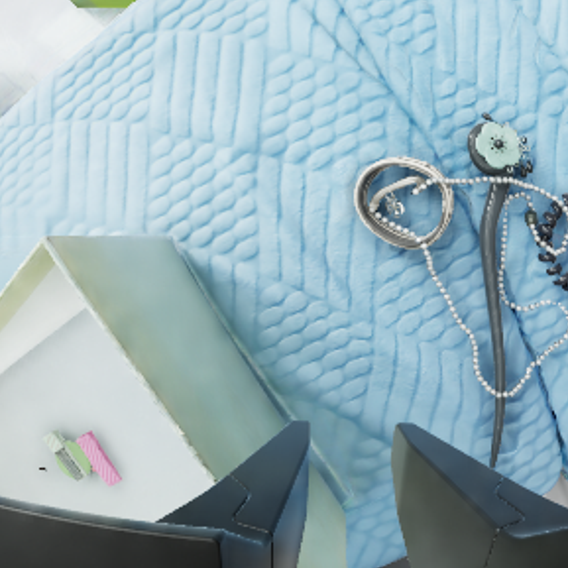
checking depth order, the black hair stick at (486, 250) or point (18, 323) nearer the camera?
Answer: The nearer one is point (18, 323).
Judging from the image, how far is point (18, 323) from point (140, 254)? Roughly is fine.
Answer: approx 6 cm
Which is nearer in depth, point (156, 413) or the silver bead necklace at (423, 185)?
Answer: The silver bead necklace at (423, 185) is closer to the camera.
